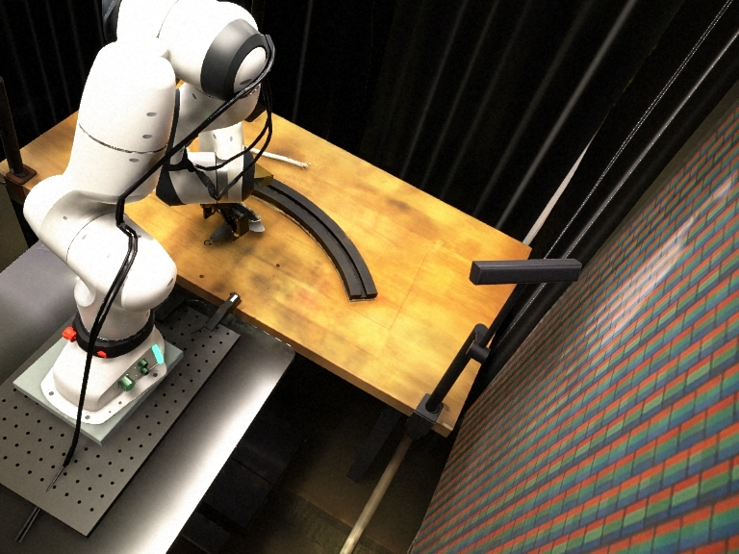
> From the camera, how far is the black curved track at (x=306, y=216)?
approximately 1.47 m
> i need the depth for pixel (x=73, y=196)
approximately 0.79 m
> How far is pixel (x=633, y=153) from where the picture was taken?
approximately 1.18 m
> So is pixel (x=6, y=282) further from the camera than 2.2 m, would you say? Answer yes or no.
no
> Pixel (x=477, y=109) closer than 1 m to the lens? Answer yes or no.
no
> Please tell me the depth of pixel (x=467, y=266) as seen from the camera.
approximately 1.53 m
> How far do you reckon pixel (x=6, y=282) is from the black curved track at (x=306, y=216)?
approximately 0.65 m
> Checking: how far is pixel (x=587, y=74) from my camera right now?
approximately 1.37 m
